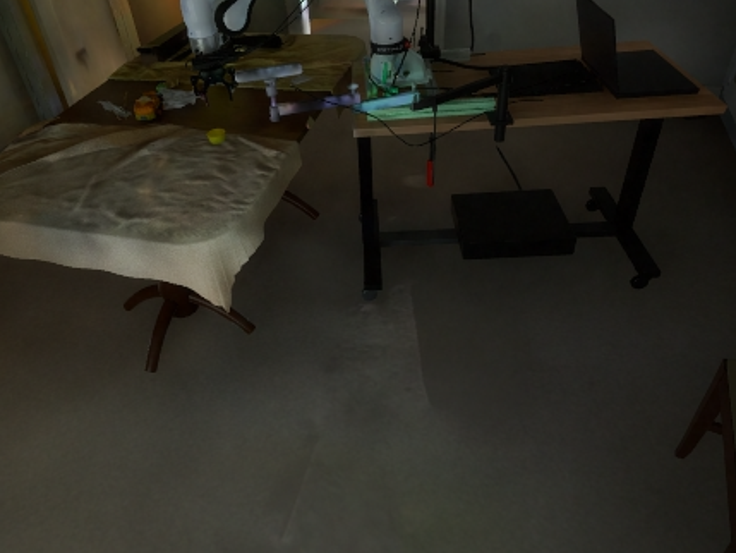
* **foreground pick, the laptop at x=649, y=78 vs the towel at x=194, y=184:** the towel
* **range to pixel x=520, y=74:** 211 cm
* **pixel x=488, y=218 depth beyond pixel x=199, y=189:** 80 cm
* **pixel x=319, y=67 vs pixel x=211, y=76 closest:** pixel x=211, y=76
